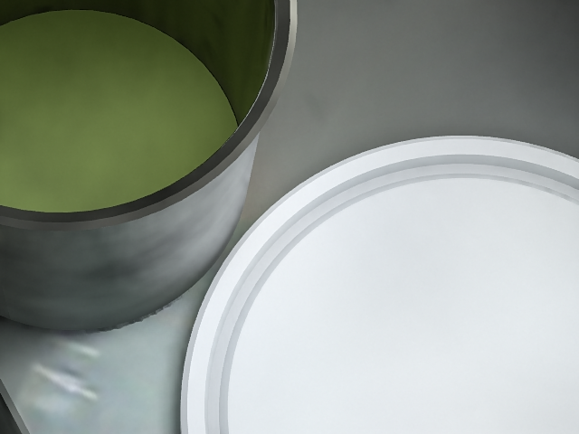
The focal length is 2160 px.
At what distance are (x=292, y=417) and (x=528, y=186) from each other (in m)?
0.17

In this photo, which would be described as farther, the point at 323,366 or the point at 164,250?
the point at 323,366

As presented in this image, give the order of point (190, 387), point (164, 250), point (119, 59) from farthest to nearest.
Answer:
point (119, 59), point (190, 387), point (164, 250)

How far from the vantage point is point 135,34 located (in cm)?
108.1

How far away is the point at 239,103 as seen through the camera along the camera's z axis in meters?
1.05

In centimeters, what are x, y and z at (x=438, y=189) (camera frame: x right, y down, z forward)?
(7.3, -1.3, 105.5)

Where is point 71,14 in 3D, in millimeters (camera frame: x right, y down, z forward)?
(-109, -101, 1083)

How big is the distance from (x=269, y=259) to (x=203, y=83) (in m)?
0.10

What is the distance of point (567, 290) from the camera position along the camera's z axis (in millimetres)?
1041

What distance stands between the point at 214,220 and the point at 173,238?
0.04 meters

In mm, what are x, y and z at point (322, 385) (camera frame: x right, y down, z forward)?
(16, 79, 1018)

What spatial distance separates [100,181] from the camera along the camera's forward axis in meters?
1.05

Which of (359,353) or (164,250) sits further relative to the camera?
(359,353)

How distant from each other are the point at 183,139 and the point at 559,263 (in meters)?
0.19

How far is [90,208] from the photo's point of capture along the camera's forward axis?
41.32 inches

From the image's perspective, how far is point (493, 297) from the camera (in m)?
1.04

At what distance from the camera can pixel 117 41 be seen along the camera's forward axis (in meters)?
1.08

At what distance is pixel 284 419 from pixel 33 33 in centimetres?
23.5

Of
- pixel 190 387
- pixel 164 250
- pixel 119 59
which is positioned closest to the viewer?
pixel 164 250

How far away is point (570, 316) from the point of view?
103.7 cm

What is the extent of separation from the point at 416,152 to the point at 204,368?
151 millimetres

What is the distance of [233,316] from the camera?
3.381ft
